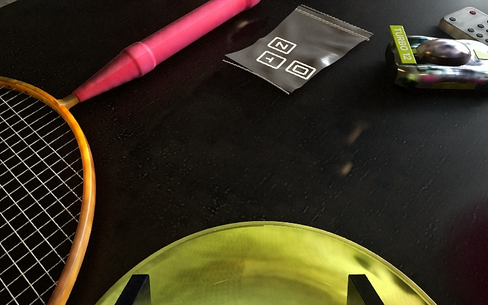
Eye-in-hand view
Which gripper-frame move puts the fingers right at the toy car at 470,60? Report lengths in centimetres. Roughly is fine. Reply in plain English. Approximately 18 cm to the right, 11 cm up and 14 cm forward.
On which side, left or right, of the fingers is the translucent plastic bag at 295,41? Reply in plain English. From what I can see, right.
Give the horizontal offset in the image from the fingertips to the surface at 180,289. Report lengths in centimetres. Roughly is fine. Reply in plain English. Looks like 4 cm to the left.
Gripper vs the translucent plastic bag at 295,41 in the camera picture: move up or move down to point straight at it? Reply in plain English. In the picture, up.
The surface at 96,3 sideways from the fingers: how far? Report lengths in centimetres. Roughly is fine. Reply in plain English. 16 cm to the left.
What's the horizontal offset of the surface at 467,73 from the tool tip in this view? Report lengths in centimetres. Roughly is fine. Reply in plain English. My estimate is 17 cm to the right.
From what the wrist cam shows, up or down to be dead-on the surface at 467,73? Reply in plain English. Up, in the image.
